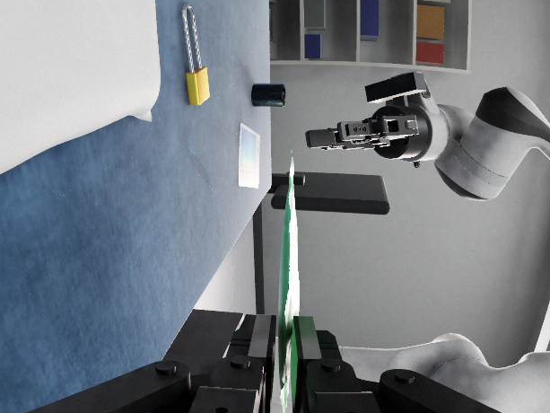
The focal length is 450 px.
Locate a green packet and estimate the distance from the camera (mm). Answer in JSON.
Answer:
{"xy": [292, 291], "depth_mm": 151}

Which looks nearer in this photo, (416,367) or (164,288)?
(164,288)

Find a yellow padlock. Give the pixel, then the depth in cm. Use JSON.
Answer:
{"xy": [199, 73], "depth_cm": 42.2}

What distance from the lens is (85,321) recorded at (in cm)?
25.9

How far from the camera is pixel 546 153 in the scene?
1.867 ft

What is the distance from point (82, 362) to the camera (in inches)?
9.97

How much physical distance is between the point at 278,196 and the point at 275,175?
6.87 inches

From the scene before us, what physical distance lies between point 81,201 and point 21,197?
0.056 metres

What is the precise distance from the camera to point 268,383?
117mm

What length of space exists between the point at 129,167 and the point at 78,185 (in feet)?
0.224

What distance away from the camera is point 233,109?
60.5cm

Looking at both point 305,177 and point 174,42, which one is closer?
point 174,42

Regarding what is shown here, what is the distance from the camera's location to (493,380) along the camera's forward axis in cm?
54.2

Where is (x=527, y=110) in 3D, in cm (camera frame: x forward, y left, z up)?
(55.2, -34.4, 14.0)

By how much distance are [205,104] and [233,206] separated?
7.13 inches

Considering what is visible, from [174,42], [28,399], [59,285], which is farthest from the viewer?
[174,42]

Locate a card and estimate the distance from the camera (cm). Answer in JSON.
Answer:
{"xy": [248, 140], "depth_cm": 70.1}

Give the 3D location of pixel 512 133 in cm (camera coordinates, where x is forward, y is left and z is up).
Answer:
(56.5, -32.5, 10.8)

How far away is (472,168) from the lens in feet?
2.024

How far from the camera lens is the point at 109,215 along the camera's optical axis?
29.0 centimetres
